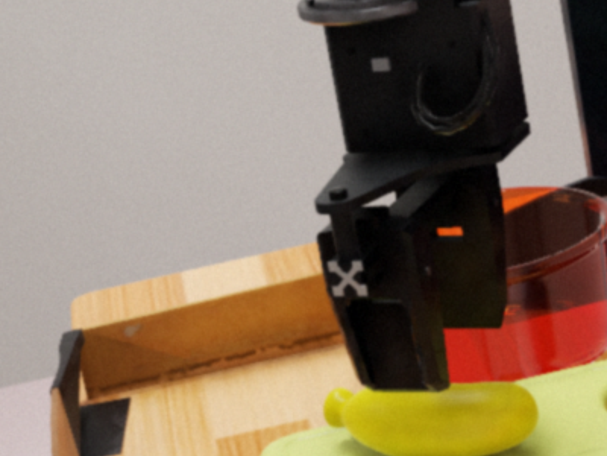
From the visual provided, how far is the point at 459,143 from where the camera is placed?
2.093 ft

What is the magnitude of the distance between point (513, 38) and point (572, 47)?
232 millimetres

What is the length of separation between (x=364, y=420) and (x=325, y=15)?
13.3 cm

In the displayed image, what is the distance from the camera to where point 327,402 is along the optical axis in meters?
0.72

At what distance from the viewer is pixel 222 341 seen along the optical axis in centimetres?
83.1

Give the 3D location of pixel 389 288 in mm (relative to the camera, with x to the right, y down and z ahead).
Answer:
(24, 17, 638)

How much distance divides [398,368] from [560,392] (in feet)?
0.30

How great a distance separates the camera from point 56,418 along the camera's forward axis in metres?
0.75

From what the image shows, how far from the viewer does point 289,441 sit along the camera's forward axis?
0.73 meters

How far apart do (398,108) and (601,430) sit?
4.95 inches

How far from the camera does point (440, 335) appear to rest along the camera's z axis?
0.65 meters

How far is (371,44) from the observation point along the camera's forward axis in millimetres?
638

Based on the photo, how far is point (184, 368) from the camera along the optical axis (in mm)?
833

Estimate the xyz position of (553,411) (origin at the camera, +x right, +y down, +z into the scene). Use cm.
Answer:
(7.7, 5.7, 71.6)

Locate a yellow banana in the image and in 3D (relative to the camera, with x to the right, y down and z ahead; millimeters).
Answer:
(410, 418), at (32, 57, 685)
